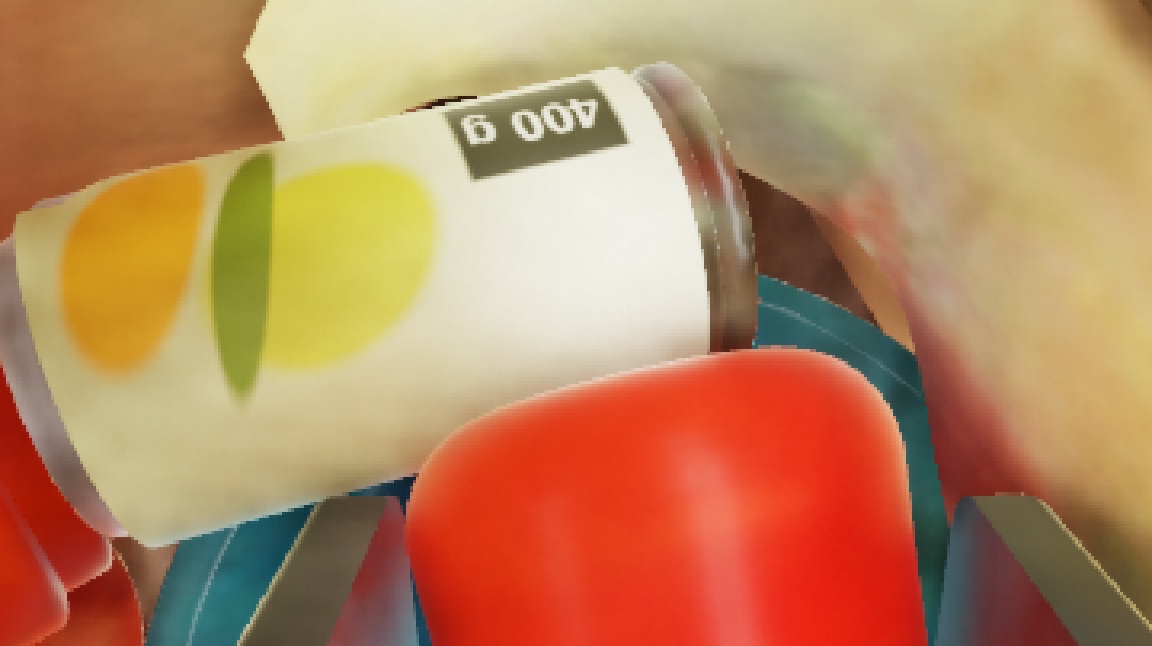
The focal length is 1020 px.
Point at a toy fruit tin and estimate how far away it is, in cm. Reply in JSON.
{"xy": [577, 193], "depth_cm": 7.8}
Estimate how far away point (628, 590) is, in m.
0.067
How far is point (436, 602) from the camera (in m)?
0.077
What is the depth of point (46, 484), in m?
0.084
